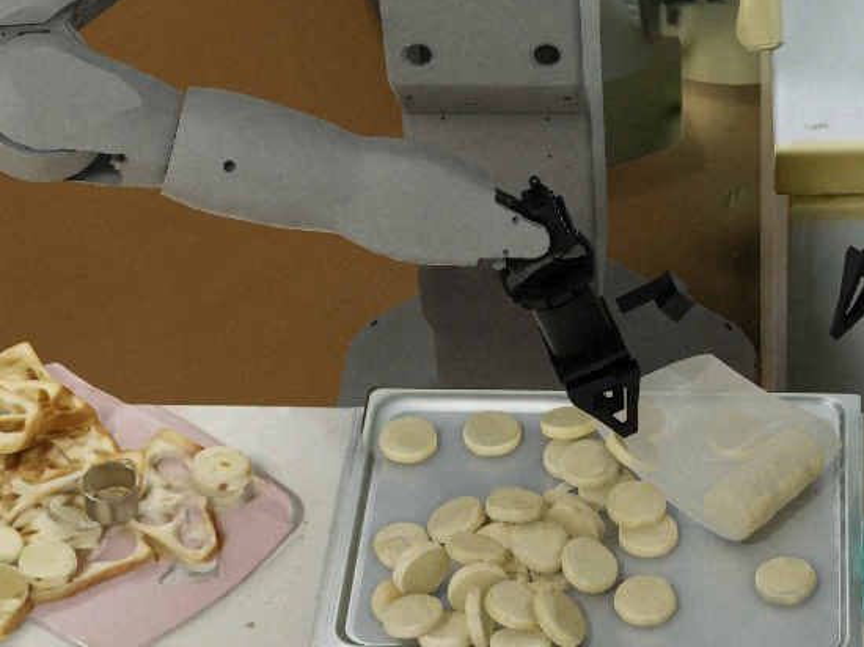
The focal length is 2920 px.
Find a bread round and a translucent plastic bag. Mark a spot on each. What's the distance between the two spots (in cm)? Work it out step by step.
Bread round: pixel (660, 533), depth ~ 261.1 cm
Translucent plastic bag: pixel (707, 468), depth ~ 260.8 cm
Gap across the image ~ 7.1 cm
Depth gap = 261.1 - 260.8 = 0.3 cm
Distance = sqrt(gap across the image**2 + depth gap**2) = sqrt(7.1**2 + 0.3**2) = 7.1 cm
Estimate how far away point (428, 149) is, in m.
2.540
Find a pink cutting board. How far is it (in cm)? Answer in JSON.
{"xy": [134, 619], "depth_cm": 256.2}
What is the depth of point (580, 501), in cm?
258.9
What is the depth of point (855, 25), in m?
3.205
